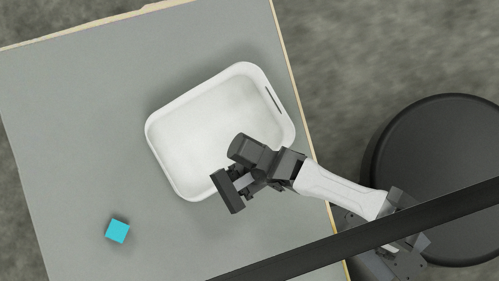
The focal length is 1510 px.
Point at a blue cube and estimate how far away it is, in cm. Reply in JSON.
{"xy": [114, 229], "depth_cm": 312.6}
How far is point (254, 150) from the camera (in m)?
2.92
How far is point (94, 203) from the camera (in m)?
3.17
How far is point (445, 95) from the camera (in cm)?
386.2
